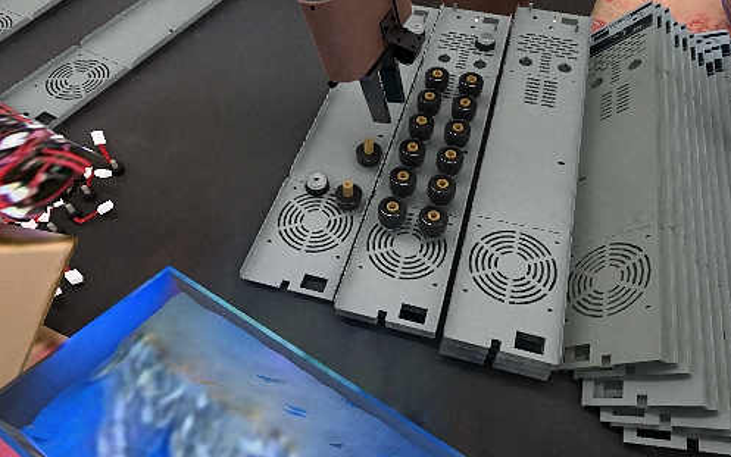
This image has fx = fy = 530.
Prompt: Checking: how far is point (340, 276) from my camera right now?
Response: 21.9 in

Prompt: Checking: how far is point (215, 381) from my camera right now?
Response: 17.6 in

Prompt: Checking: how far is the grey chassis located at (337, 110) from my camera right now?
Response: 27.9 in

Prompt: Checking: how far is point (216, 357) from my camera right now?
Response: 18.1 in

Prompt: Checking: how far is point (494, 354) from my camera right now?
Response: 19.8 in

